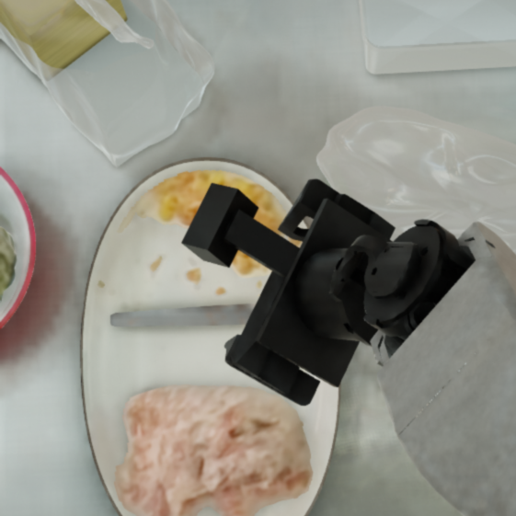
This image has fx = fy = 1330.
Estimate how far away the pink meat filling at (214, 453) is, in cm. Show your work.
Physical size: about 14.0 cm
Edge pixels: (124, 462), (308, 445)
Size in pixels = sqrt((308 - 124)^2 + (462 - 445)^2) = 185 px
Depth = focal length * physical size / size in pixels = 1330 * 14.0 / 185 = 100.6 cm
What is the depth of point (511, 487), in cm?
58.7
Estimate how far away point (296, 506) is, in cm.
100.5
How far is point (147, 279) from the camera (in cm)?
104.6
